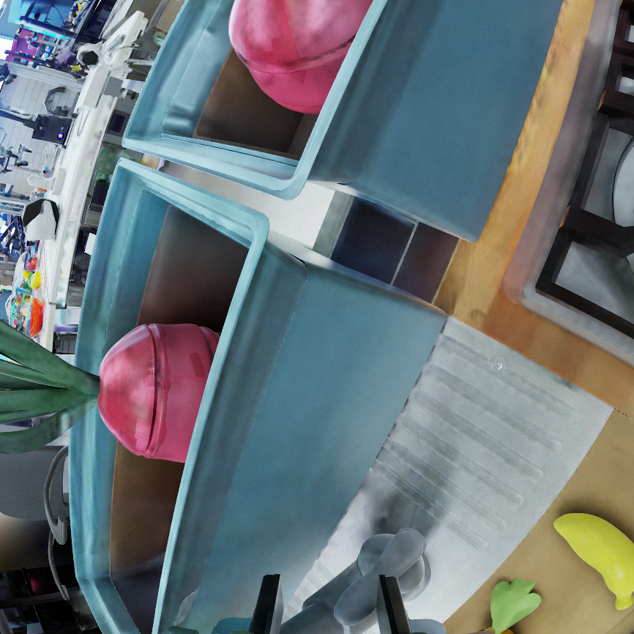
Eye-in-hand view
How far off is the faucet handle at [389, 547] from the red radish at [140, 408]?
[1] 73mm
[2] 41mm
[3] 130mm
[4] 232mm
[3] 130mm

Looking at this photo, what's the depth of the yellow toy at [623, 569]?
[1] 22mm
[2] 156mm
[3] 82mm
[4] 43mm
[2] 156mm

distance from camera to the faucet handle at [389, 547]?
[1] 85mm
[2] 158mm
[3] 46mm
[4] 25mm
[2] 158mm

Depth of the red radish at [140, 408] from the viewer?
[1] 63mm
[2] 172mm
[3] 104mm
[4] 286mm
[3] 104mm

